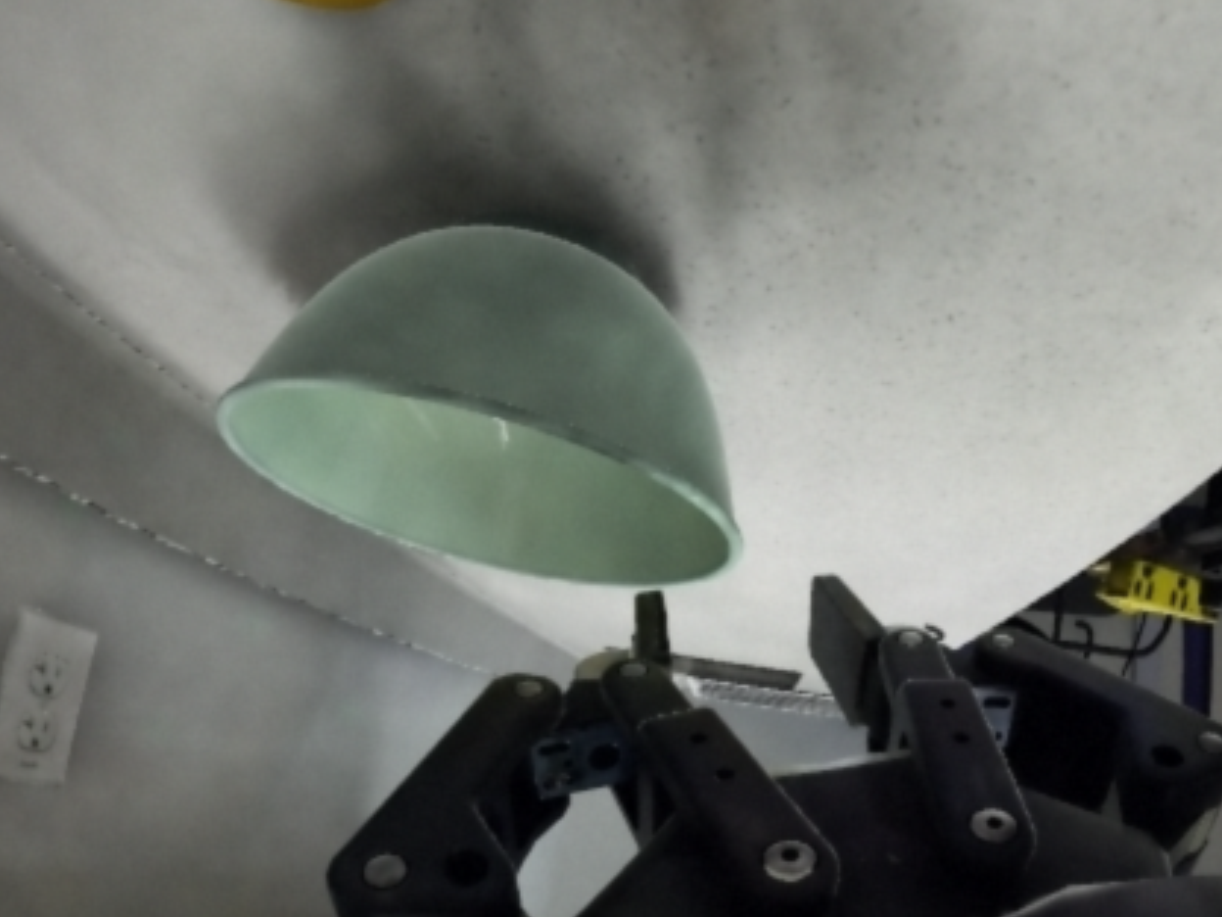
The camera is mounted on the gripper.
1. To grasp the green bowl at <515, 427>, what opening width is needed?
about 11.6 cm
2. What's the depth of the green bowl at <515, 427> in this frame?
about 29.2 cm
